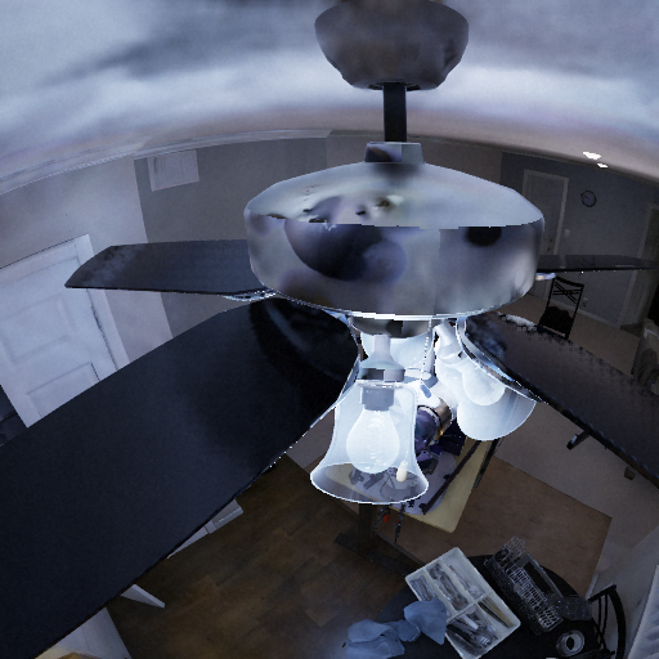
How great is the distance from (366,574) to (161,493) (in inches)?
88.32

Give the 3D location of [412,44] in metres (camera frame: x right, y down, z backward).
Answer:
(0.063, -0.218, -0.191)

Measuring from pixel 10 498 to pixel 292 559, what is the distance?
2.290m

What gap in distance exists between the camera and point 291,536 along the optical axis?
2.068m

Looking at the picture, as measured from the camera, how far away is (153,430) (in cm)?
18.2

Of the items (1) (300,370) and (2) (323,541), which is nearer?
(1) (300,370)

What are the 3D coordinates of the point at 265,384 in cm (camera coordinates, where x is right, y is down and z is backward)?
(-4.2, 3.6, -21.9)

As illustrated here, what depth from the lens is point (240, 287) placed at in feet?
1.244

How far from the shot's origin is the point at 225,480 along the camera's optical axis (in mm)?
165

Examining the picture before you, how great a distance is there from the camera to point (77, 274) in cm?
55.4

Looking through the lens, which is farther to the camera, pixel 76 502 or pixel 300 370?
pixel 300 370

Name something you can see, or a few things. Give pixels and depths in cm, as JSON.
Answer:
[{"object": "light blue towel", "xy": [431, 624], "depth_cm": 94.2}, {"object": "chair", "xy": [610, 590], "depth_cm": 81.0}, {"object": "white cutlery tray", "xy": [462, 564], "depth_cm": 120.5}, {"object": "grey dishwasher cutlery basket", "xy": [543, 603], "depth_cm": 86.2}, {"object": "ceiling fan", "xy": [372, 443], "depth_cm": 29.4}]

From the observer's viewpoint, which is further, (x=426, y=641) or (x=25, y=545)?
(x=426, y=641)

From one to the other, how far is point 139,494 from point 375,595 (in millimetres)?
2213

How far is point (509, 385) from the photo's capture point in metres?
0.194

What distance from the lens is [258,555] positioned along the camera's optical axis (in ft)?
6.325

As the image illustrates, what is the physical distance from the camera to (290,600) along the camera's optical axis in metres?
1.647

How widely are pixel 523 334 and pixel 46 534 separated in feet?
1.172
